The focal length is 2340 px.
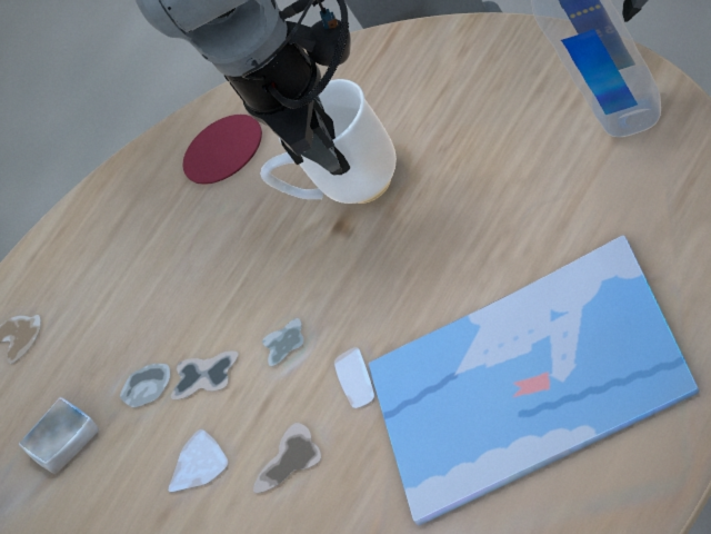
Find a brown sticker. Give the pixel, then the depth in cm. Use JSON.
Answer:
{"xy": [293, 439], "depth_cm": 211.4}

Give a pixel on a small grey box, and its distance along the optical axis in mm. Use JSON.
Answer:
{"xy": [53, 438], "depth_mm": 2250}

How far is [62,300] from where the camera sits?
241.3cm

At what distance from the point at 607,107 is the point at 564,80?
0.438ft

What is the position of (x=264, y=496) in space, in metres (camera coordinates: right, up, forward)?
(-0.081, -0.205, 2.089)

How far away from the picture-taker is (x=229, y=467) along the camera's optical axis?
2.135 m

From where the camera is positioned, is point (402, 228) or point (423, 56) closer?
point (402, 228)

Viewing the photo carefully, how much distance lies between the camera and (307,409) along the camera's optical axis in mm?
2135

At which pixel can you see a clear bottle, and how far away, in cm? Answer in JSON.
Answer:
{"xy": [603, 55], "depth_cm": 208.3}

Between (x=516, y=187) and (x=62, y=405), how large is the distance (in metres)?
0.488

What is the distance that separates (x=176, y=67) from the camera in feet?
13.193

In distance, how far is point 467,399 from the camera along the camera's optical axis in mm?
2039

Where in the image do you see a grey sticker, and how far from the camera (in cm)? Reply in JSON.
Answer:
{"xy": [278, 352], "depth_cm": 220.0}

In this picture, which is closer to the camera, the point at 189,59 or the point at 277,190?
the point at 277,190

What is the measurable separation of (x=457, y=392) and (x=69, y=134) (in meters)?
2.105

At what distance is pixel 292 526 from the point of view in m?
2.049

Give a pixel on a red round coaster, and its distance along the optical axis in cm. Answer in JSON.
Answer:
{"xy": [243, 137], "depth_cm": 243.8}

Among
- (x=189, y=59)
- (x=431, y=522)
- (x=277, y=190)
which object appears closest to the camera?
(x=431, y=522)

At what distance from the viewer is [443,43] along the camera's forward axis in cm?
238.4

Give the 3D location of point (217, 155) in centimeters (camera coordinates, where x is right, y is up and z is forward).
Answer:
(-14.4, 11.7, 244.0)

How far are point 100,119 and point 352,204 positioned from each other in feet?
5.912

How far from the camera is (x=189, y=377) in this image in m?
2.237

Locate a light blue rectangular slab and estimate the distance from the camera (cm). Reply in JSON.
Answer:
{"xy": [497, 406], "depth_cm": 201.6}
